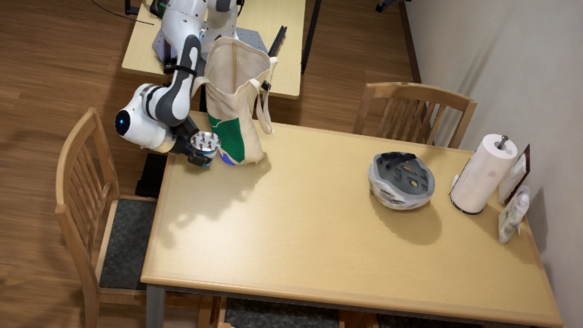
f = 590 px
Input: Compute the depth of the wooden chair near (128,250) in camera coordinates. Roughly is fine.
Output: About 2.1 meters
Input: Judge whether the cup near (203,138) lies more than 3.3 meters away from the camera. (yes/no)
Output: No
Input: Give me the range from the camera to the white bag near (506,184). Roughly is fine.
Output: About 2.1 meters
